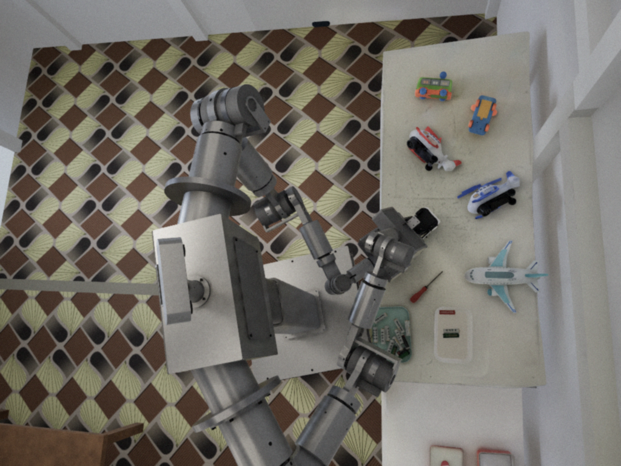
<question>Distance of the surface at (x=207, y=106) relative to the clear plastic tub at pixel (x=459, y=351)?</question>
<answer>1.06 metres</answer>
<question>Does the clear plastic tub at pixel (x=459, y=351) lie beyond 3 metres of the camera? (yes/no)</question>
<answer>no</answer>
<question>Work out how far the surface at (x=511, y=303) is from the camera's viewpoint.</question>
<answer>1.47 metres</answer>
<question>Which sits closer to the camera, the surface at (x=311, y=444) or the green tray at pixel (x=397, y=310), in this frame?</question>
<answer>the surface at (x=311, y=444)</answer>
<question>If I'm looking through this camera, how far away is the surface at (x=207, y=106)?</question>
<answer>1.25 metres</answer>
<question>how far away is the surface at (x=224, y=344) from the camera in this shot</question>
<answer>1.00 metres</answer>
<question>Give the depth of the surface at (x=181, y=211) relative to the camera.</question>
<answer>1.17 metres</answer>
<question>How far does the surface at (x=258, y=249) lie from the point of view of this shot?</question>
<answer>1.32 metres</answer>
